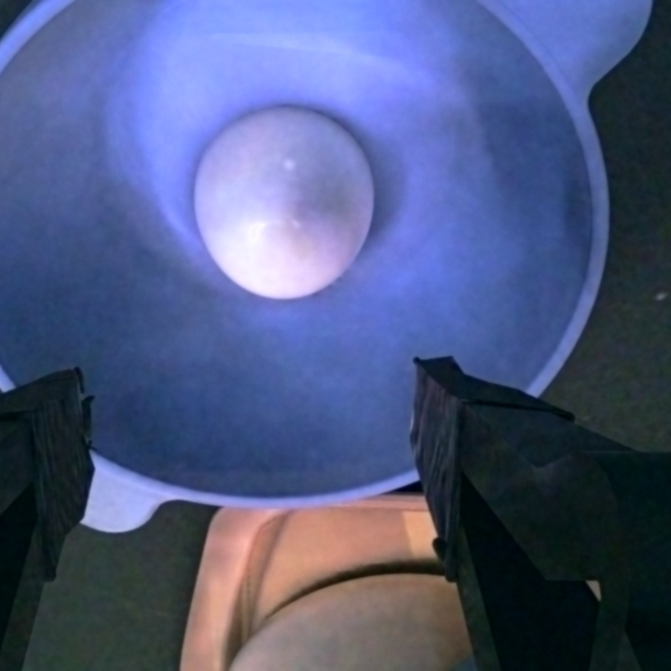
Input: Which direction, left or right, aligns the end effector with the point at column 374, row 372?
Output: It's right for the point at column 374, row 372.
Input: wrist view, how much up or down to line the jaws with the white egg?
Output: About 11 mm up.
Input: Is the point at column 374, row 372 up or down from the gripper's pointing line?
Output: Move the gripper down.
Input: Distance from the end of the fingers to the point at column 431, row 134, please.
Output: 91 mm away.
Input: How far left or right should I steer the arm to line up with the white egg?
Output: 7 mm to the right, more or less.
